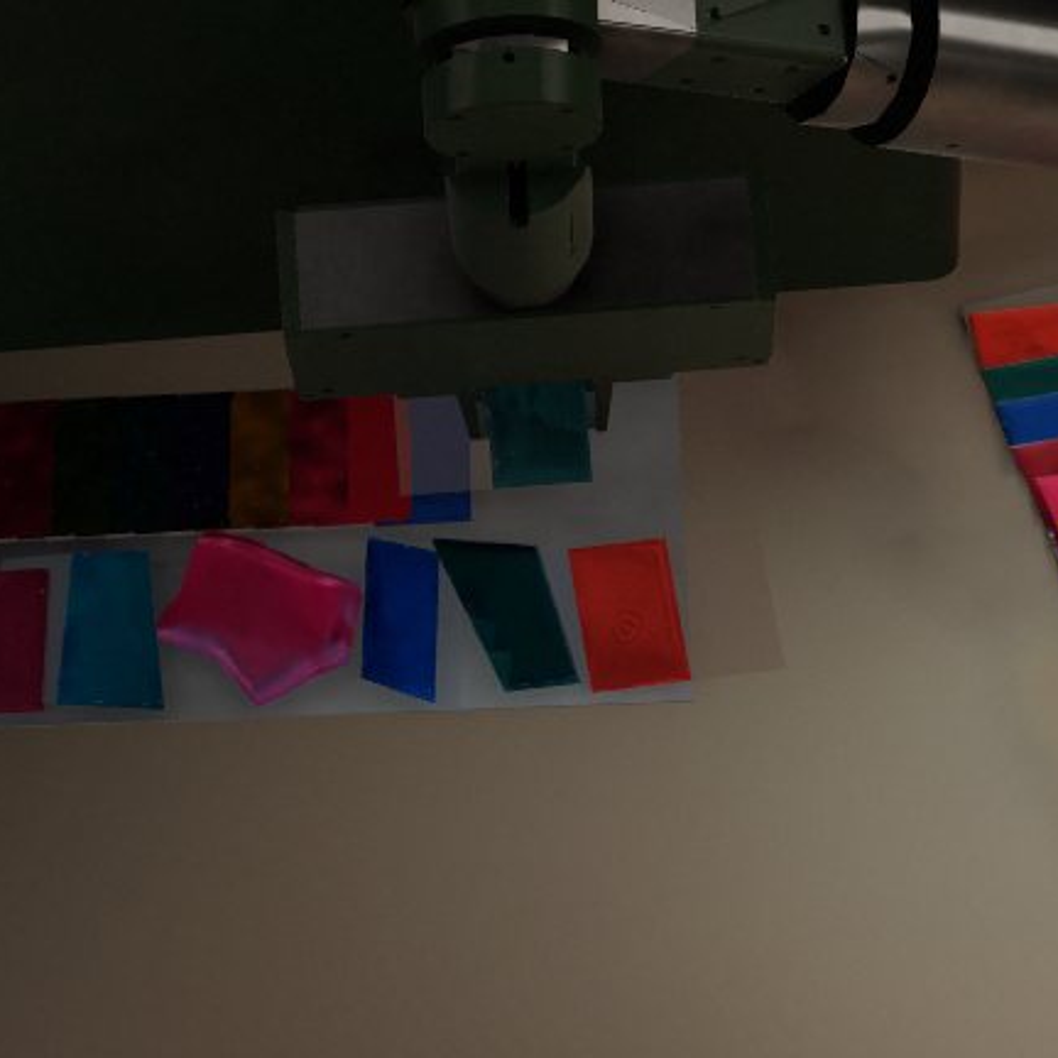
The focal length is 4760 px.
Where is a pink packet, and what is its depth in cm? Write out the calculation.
Position in the image: (255, 606)
Edge pixels: (184, 581), (347, 665)
Span in the image = √((347 - 184)² + (665 - 581)²) = 183 px
Real span ≈ 6.6 cm
Distance = focal length · real span / span in the image = 4760 · 6.6 / 183 = 171.7 cm
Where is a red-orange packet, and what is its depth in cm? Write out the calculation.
Position in the image: (682, 606)
Edge pixels: (580, 621), (771, 597)
Span in the image = √((771 - 580)² + (621 - 597)²) = 193 px
Real span ≈ 6.6 cm
Distance = focal length · real span / span in the image = 4760 · 6.6 / 193 = 162.8 cm
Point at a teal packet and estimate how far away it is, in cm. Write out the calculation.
Position in the image: (486, 584)
Edge pixels: (467, 618), (575, 599)
Span in the image = √((575 - 467)² + (618 - 599)²) = 110 px
Real span ≈ 4.0 cm
Distance = focal length · real span / span in the image = 4760 · 4.0 / 110 = 173.1 cm
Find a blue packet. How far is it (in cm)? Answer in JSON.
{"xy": [106, 647], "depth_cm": 164.2}
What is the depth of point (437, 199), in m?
1.497
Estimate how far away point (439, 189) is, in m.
1.602
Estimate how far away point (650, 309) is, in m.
1.482
